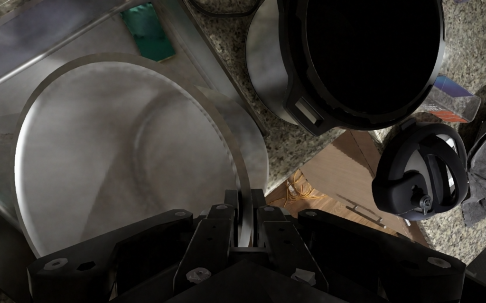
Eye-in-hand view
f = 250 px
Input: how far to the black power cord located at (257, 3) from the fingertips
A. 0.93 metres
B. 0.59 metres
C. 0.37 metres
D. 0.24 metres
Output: C
